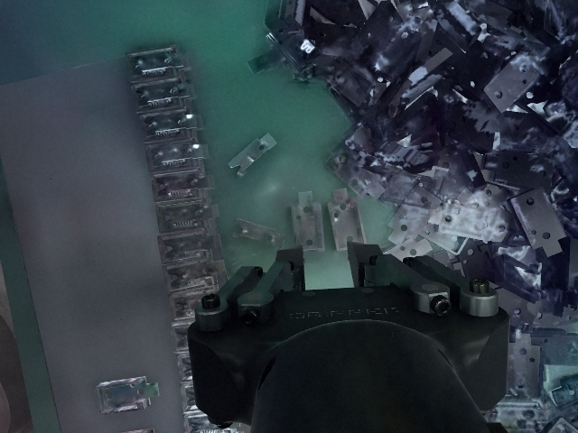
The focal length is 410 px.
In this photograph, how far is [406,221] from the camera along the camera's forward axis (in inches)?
9.96

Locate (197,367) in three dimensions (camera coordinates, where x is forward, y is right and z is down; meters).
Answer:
(0.117, -0.026, 0.043)

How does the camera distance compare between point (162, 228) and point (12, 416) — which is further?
point (12, 416)

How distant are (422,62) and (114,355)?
0.26 metres

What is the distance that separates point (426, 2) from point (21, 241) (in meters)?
0.30

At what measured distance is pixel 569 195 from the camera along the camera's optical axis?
237 mm

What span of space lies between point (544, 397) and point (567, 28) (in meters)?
0.22

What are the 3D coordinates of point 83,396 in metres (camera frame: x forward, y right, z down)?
(0.270, -0.135, 0.118)

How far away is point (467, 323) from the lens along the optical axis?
11.2cm

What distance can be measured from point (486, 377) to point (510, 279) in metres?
0.16

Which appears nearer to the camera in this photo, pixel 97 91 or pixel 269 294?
pixel 269 294

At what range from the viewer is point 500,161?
0.23m

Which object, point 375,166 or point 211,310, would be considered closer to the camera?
point 211,310

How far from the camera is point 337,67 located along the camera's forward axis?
0.25m

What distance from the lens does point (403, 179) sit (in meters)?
0.25

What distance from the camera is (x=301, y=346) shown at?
88mm

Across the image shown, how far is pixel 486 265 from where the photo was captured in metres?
0.25

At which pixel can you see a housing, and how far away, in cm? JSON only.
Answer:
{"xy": [183, 213], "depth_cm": 25.6}
